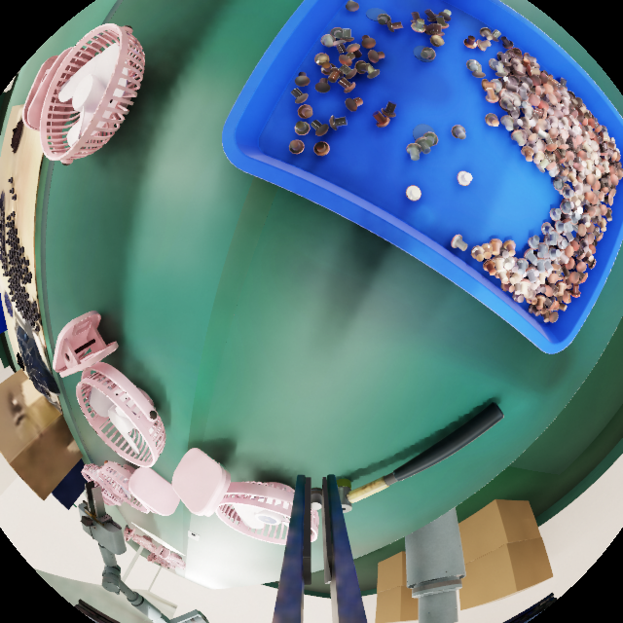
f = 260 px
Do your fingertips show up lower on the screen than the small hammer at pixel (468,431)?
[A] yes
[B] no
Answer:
A
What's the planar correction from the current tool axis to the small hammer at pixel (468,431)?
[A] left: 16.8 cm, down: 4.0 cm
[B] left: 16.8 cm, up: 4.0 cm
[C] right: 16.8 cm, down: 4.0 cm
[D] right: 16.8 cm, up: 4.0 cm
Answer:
C
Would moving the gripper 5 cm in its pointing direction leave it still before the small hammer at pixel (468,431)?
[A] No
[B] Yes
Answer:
B
